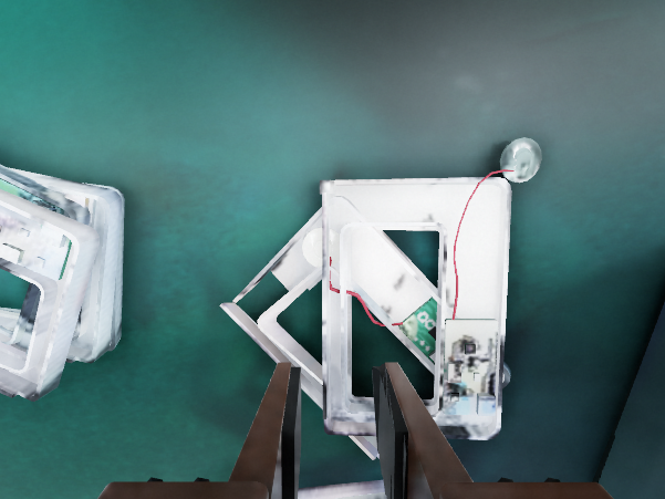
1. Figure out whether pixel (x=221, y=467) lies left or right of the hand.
Left.
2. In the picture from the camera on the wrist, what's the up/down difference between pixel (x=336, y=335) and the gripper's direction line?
Up 1.2 centimeters.
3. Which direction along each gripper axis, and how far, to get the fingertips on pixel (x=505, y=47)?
Right 5.8 centimeters, up 11.5 centimeters, forward 2.5 centimeters.
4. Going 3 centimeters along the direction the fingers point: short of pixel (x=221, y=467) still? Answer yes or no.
Yes.
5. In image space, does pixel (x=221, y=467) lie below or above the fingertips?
Below.
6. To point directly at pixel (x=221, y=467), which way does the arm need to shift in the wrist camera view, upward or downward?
Down.
